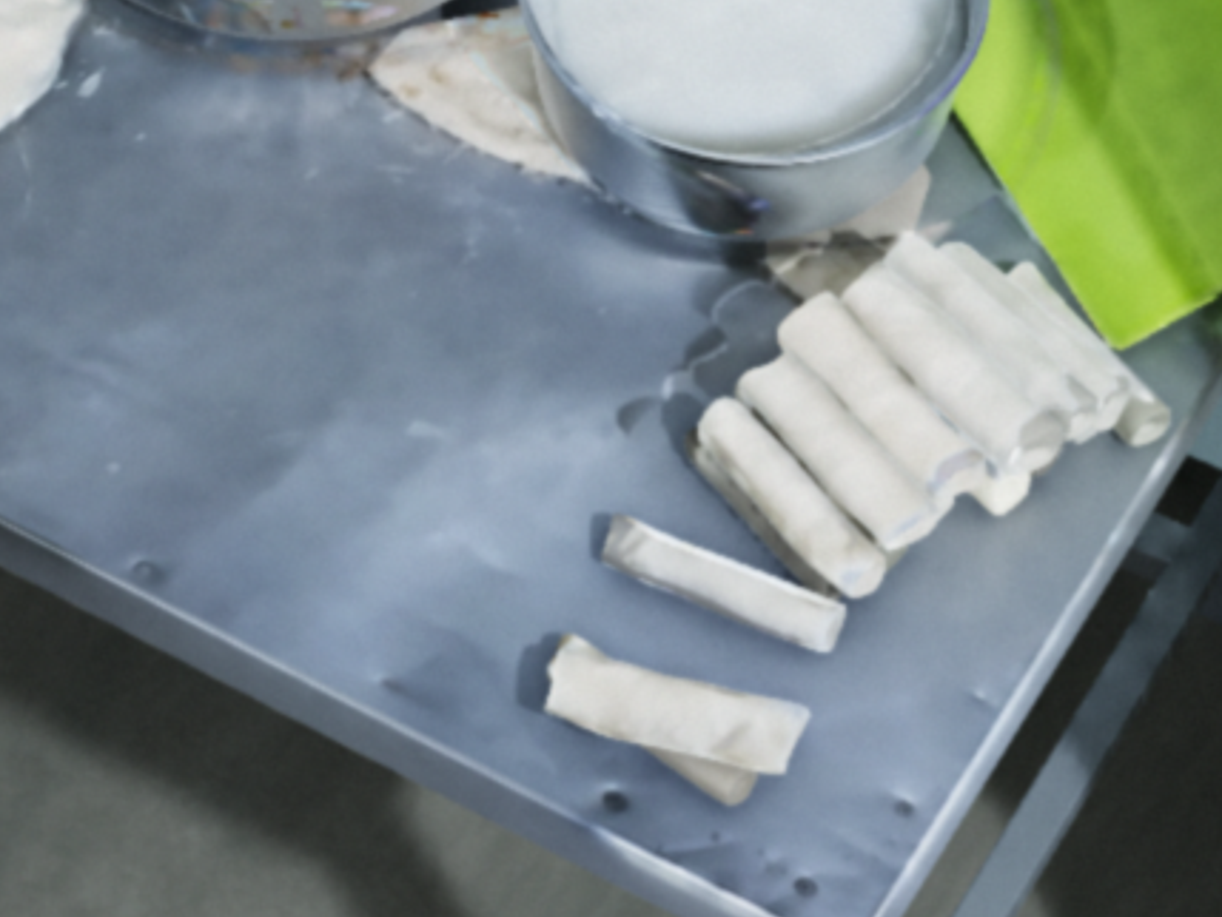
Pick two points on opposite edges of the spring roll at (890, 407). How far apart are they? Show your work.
True size ≈ 10.0 cm
Edge pixels: (797, 310), (970, 489)
Apparent size = √((970 - 797)² + (489 - 310)²) = 249 px
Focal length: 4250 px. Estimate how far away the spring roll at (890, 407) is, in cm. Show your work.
Depth = focal length × true size / apparent size = 4250 × 10.0 / 249 = 170.7 cm
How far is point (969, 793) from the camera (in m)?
1.680
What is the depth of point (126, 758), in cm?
237.5
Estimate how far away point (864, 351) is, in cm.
169.0
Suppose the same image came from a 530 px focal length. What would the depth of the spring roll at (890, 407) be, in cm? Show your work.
Depth = focal length × true size / apparent size = 530 × 10.0 / 249 = 21.3 cm
